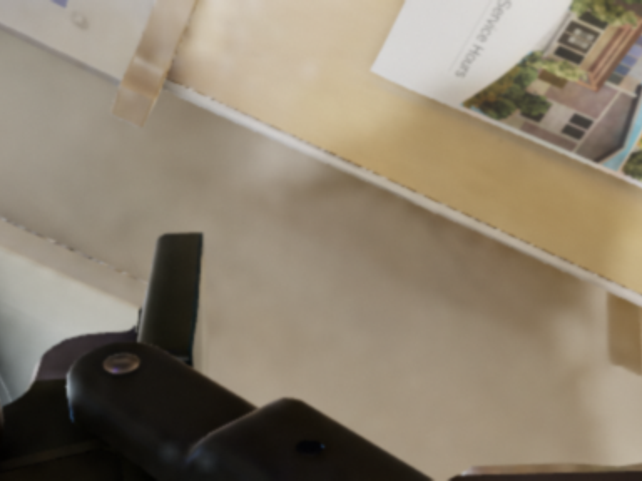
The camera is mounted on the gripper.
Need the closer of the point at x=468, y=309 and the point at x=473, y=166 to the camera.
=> the point at x=473, y=166
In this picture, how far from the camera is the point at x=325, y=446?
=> 9.0 cm
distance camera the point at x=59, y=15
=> 62.6 cm
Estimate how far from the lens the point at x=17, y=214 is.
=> 56.6 cm
